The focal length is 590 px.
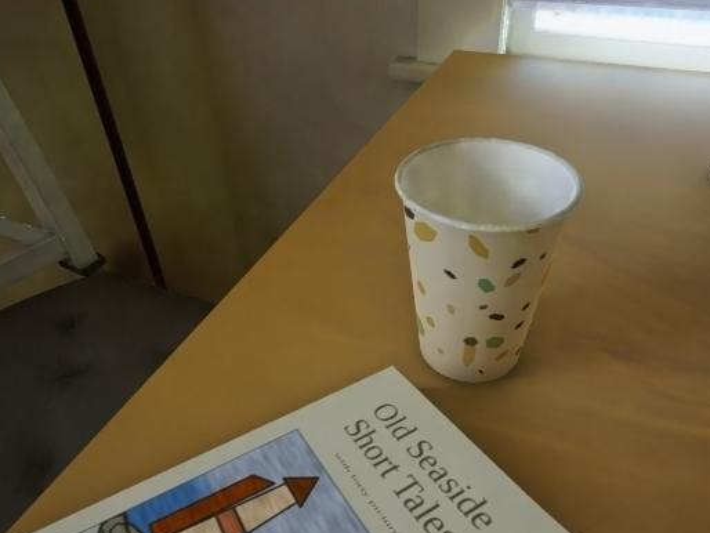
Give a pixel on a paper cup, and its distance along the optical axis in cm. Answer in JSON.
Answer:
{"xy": [471, 200], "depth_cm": 32.8}

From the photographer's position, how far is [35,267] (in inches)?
32.98

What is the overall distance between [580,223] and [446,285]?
21.6 centimetres

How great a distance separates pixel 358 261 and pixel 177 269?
1.09 meters

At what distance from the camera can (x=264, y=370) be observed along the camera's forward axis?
13.29 inches

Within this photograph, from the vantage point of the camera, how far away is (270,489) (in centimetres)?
24.4

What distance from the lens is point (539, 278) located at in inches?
10.90

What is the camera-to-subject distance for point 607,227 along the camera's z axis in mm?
437

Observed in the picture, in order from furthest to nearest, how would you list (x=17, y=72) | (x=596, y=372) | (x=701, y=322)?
(x=17, y=72)
(x=701, y=322)
(x=596, y=372)

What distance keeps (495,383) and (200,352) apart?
0.566ft

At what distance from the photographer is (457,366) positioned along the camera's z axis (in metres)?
0.31

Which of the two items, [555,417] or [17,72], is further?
[17,72]

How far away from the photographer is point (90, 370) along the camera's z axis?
0.71 meters

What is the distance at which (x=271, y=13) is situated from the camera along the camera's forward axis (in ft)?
3.09

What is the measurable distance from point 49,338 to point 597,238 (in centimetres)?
66.0

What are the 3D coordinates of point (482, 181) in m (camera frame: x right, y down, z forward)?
(0.071, -0.047, 0.322)

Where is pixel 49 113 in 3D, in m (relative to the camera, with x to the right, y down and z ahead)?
(-0.554, -0.277, 1.101)

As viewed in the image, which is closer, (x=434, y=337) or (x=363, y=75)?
(x=434, y=337)
